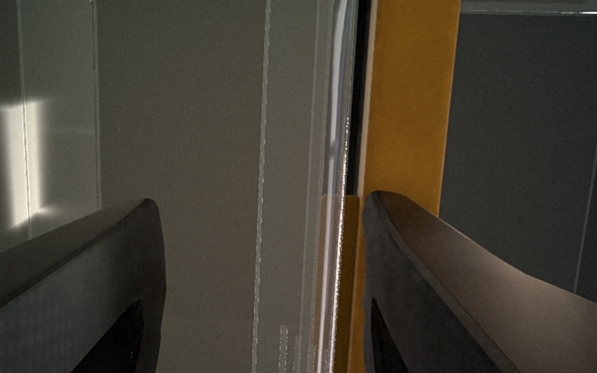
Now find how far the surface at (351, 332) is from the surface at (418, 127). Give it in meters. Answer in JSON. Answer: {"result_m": 0.034}
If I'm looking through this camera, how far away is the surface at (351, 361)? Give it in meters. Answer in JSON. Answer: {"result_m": 0.101}
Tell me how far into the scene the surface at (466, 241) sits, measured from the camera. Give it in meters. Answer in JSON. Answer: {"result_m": 0.061}
